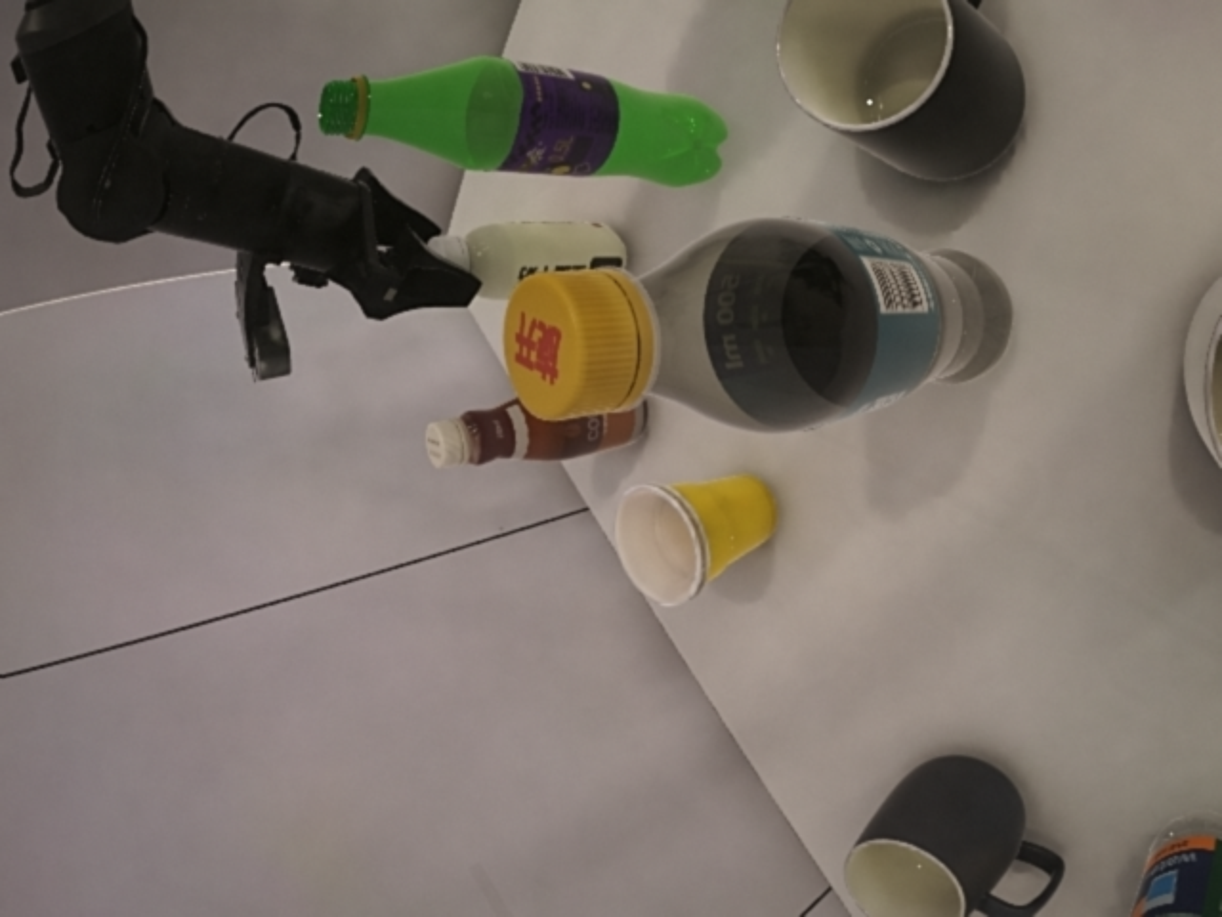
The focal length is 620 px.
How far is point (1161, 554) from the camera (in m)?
0.20
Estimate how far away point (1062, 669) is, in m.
0.25
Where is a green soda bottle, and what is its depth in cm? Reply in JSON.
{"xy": [560, 109], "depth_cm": 26.8}
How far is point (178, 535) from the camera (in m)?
0.39
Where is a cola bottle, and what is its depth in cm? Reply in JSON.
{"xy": [797, 285], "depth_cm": 13.4}
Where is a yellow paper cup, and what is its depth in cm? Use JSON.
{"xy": [747, 511], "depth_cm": 36.8}
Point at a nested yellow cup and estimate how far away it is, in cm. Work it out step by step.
Position in the image: (676, 551)
Edge pixels: (631, 489), (687, 600)
Size in the image = sqrt((687 - 631)^2 + (600 - 489)^2) = 124 px
True size: about 7.3 cm
Distance from the camera = focal length * true size / size in the image = 620 * 7.3 / 124 = 36.5 cm
